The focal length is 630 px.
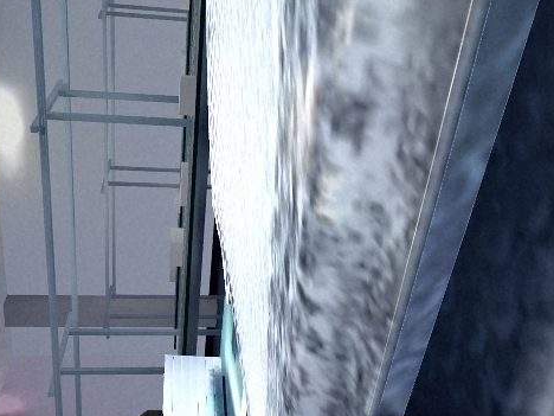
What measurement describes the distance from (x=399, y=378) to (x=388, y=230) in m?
0.03

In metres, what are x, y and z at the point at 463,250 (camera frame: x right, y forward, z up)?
(0.029, 0.099, -0.007)

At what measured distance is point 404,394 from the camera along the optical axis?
8.9cm

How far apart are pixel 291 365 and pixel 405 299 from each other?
3.2cm

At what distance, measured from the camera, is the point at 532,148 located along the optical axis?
0.262 ft

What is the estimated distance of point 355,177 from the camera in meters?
0.06

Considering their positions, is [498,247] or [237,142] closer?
[498,247]

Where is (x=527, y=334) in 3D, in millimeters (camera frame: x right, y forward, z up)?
(33, 84, -17)

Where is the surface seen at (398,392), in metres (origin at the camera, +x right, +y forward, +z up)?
(0.017, 0.087, -0.025)

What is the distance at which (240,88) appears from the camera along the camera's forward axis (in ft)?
0.44

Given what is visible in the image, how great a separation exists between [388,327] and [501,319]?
3.1cm

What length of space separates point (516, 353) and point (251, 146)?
0.06 meters

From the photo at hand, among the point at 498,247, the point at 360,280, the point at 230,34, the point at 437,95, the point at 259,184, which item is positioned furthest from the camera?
the point at 230,34

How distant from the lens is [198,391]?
1.17 metres

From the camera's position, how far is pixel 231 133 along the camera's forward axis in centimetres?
17.1

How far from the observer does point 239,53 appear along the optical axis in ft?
0.43

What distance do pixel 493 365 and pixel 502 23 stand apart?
5.8 cm

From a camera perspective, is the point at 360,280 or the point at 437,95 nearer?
the point at 437,95

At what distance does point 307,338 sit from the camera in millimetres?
81

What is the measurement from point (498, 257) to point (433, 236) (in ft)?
0.09

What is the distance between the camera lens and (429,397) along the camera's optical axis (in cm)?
11.4

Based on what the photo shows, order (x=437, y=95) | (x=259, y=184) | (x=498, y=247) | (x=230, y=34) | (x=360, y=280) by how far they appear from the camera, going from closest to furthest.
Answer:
(x=437, y=95) → (x=360, y=280) → (x=498, y=247) → (x=259, y=184) → (x=230, y=34)

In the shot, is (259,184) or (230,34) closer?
(259,184)
